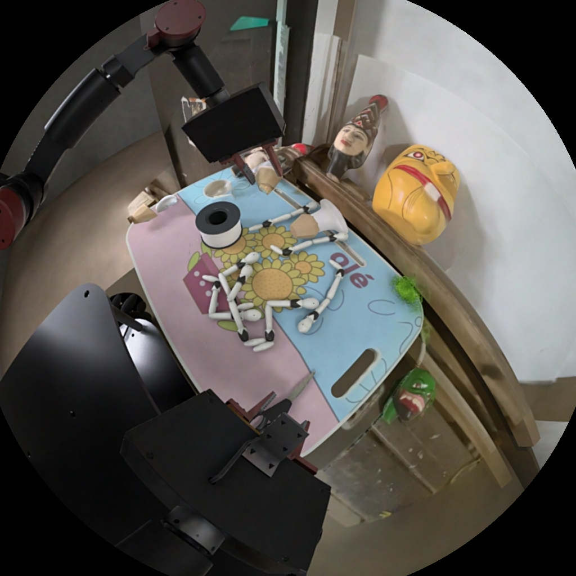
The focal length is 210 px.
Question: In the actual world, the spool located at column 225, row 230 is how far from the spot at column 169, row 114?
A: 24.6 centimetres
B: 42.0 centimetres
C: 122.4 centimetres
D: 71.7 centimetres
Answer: D

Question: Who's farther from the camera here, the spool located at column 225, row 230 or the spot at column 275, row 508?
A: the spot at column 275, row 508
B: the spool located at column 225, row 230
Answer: B

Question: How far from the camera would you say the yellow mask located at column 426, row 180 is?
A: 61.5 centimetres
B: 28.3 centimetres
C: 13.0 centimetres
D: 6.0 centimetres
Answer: B

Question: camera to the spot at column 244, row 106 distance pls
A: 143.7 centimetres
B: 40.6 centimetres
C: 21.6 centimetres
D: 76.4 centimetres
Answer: C

